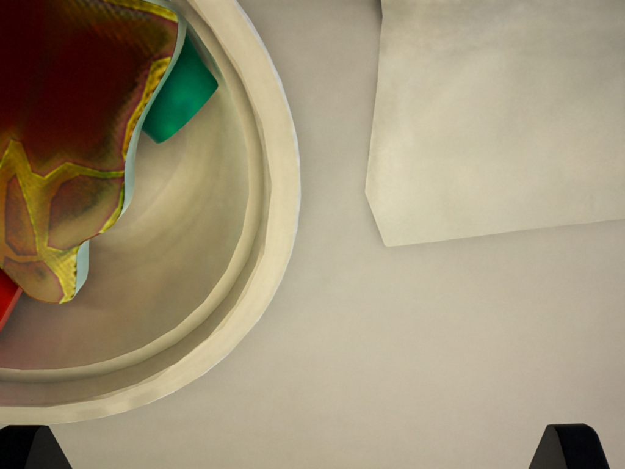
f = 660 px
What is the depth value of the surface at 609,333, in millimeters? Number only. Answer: 273
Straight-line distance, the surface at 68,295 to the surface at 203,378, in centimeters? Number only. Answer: 10.0
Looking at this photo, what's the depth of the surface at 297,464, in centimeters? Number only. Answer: 29.8
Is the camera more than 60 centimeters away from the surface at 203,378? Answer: no
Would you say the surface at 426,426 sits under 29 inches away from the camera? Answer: yes
